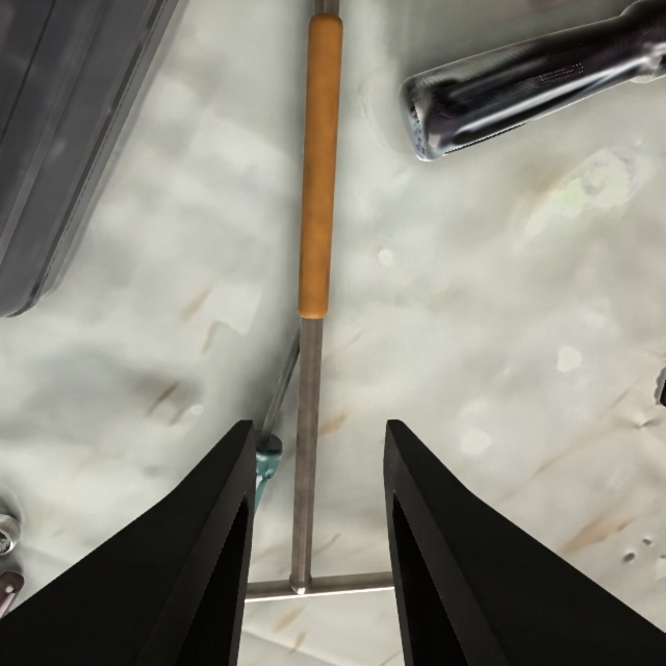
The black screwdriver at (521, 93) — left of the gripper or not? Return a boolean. false
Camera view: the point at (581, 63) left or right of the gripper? right
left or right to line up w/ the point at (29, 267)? left
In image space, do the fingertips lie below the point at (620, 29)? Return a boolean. true
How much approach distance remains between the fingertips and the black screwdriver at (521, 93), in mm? 87 millimeters
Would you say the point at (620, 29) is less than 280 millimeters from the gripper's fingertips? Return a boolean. true
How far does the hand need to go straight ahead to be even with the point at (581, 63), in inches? 3.6 inches
